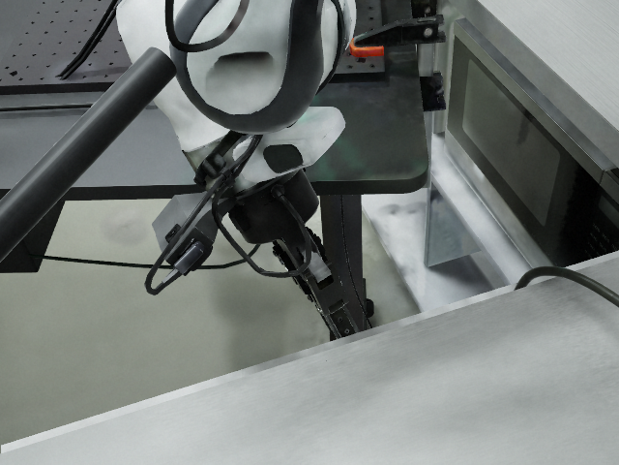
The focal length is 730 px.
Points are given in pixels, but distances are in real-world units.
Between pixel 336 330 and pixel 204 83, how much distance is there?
0.959 feet

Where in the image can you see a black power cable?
(591, 283)

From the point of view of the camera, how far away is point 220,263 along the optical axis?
6.299 ft

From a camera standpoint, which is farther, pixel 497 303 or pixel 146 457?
pixel 497 303

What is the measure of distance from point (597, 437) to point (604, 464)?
21 mm

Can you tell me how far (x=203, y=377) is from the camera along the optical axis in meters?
1.67

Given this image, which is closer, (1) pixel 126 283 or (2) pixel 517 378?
(2) pixel 517 378

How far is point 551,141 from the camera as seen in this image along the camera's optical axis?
99.7cm

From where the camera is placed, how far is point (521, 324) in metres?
0.59

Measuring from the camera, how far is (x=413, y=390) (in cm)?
55.8

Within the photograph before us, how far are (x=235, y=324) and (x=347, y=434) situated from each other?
1.26m

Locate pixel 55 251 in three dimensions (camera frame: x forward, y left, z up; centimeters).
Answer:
(199.2, 69.6, -5.2)

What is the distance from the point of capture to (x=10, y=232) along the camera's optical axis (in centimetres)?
37.8

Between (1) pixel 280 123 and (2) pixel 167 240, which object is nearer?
(1) pixel 280 123

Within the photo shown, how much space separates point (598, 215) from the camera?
0.94 metres

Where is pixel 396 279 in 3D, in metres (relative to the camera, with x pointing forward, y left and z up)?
(1.839, -0.217, -0.118)

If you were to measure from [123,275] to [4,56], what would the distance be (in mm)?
1089

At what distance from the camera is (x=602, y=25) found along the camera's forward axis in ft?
2.96
